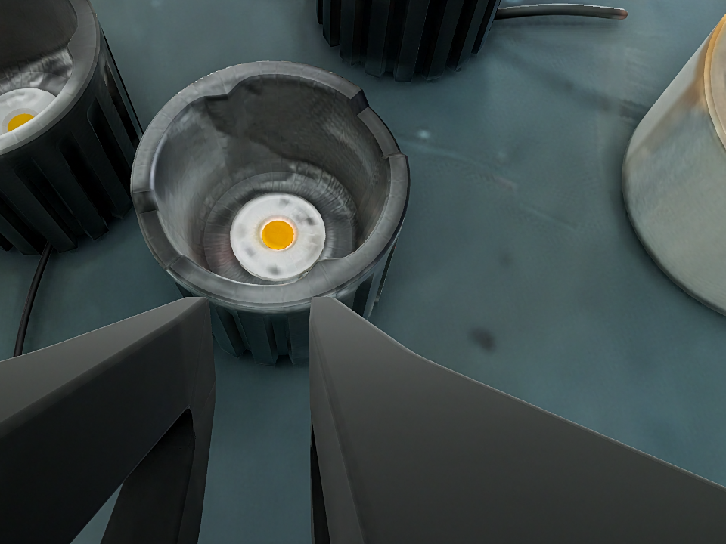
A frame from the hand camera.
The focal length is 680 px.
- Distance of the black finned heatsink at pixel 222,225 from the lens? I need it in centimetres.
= 18.0
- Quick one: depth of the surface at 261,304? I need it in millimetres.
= 137
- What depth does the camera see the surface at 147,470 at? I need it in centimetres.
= 6.9
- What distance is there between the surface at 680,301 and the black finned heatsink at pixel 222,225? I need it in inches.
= 5.2
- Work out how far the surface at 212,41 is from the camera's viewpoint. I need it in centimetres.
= 22.7
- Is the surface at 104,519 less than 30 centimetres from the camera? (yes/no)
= Yes
